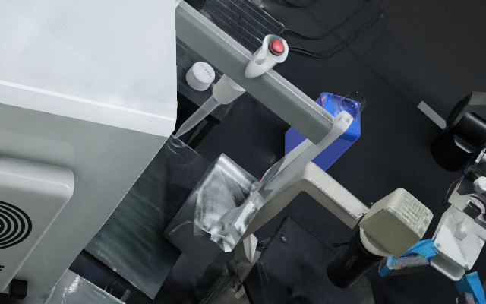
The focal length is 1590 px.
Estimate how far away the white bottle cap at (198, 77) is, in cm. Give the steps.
Real size: about 4.5 cm
Edge pixels: (190, 86), (210, 66)
Size in pixels = sqrt((210 - 190)^2 + (86 - 66)^2) = 28 px
Distance = focal length * real size / size in pixels = 1590 * 4.5 / 28 = 255.5 cm
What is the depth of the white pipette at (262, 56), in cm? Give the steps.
Real size: about 3.0 cm
Edge pixels: (255, 51), (274, 64)
Size in pixels = sqrt((274 - 255)^2 + (64 - 51)^2) = 23 px
Distance = focal length * real size / size in pixels = 1590 * 3.0 / 23 = 207.4 cm
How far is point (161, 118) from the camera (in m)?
1.79
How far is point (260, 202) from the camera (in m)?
2.22
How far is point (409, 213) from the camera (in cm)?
213.2
